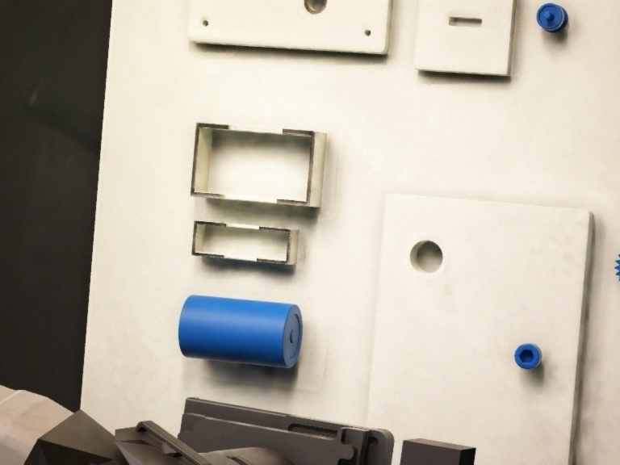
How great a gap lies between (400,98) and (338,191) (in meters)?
0.06

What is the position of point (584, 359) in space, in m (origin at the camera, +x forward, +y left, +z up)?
(0.973, -0.139, -0.064)

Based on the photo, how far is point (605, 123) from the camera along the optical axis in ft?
3.18

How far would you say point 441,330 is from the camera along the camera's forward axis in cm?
98.1

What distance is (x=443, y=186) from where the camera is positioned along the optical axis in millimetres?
995

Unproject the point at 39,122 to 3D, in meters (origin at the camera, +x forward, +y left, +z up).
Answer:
(1.070, 0.151, 0.061)

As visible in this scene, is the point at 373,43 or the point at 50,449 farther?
the point at 373,43

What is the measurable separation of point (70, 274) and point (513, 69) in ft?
0.89

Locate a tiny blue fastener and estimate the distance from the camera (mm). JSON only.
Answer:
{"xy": [528, 358], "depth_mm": 958}

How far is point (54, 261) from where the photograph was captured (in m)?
1.07

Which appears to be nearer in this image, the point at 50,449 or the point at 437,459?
the point at 50,449

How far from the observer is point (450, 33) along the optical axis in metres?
0.98

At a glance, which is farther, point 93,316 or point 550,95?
point 93,316

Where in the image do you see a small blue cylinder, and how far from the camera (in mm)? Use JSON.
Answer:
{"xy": [555, 19], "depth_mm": 964}

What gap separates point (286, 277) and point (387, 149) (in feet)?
0.28

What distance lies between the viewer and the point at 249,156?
1026 millimetres

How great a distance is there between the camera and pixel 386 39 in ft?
3.27

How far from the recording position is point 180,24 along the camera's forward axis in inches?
40.86

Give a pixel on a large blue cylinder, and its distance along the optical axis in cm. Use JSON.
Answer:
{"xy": [211, 338], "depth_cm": 99.8}

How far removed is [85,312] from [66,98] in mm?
119
